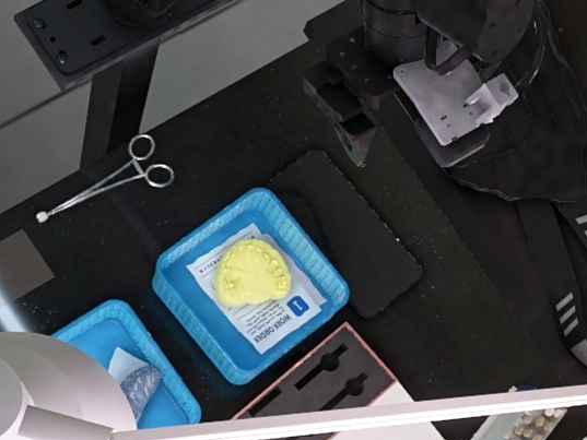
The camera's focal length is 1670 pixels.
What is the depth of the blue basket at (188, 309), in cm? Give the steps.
Physical span ≈ 14.0 cm
Edge pixels: (188, 332), (307, 235)
Span in the image = √((307 − 188)² + (332 − 235)²) = 154 px
Depth = focal length × physical span / span in the image = 1670 × 14.0 / 154 = 151.8 cm
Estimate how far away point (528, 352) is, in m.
1.62
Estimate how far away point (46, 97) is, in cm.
230.2
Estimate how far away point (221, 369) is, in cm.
152.0
